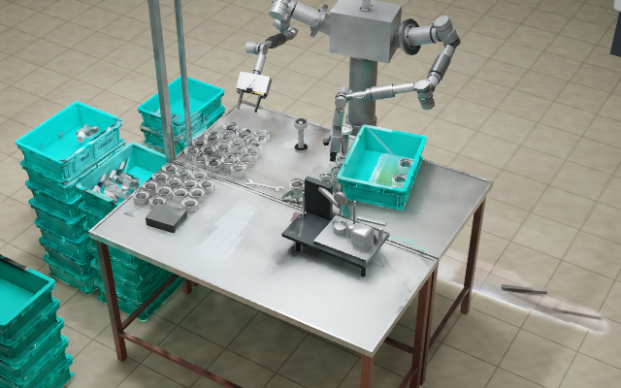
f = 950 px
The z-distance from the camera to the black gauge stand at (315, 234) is 13 feet.
